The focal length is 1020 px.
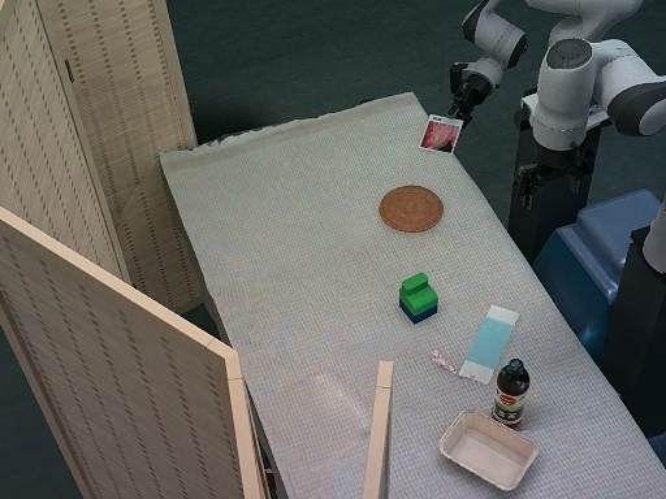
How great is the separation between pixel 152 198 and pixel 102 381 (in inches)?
57.77

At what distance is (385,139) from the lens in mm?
2713

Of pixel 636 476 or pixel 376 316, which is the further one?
pixel 376 316

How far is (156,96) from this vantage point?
259.3cm

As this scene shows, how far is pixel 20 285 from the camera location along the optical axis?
53.13 inches

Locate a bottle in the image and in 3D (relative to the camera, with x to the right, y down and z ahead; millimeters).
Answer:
[504,402], at (342, 305, 2040)

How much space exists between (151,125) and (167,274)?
574 mm

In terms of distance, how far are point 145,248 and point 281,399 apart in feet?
3.02

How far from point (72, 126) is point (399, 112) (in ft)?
3.79

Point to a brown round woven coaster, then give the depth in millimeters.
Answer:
(403, 208), 2532 millimeters

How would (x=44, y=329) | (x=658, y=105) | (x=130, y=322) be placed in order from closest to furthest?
(x=130, y=322) < (x=44, y=329) < (x=658, y=105)

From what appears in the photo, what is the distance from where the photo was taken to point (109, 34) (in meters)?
2.39

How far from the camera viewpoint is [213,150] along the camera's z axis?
2.72 metres

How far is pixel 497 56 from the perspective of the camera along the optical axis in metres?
2.76

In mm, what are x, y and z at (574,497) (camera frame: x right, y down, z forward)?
(473, 486, 2003)

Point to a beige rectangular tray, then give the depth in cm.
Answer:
(514, 456), 206.6 cm

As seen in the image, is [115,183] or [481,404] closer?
[481,404]

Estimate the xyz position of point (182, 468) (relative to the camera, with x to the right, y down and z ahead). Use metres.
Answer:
(-0.210, 0.306, 1.425)

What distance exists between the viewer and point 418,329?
2.29 metres

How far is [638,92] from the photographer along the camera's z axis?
5.158ft

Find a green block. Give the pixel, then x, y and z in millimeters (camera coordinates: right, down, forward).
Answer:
(420, 295), at (196, 103, 2274)
